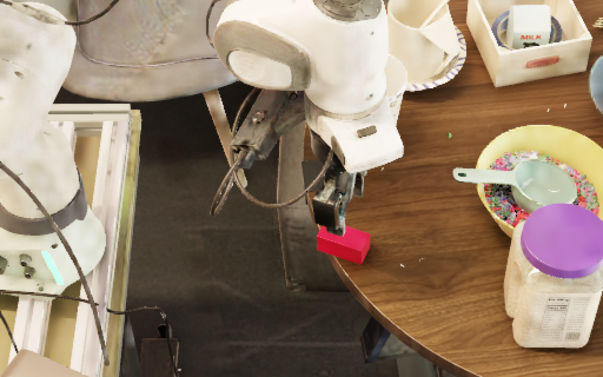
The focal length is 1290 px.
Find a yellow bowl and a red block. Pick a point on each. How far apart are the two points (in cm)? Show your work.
Yellow bowl: at (587, 160), depth ≈ 161.5 cm
Red block: at (357, 246), depth ≈ 155.9 cm
Gap across the image ≈ 31.0 cm
Depth gap = 161.5 − 155.9 = 5.6 cm
Total distance = √(gap across the image² + depth gap²) = √(31.0² + 5.6²) = 31.5 cm
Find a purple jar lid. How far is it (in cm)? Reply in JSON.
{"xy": [580, 252], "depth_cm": 139.1}
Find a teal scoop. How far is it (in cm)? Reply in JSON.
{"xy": [527, 184], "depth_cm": 161.6}
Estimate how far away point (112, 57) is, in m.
2.686
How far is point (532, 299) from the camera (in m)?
1.418
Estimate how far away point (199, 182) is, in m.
2.984
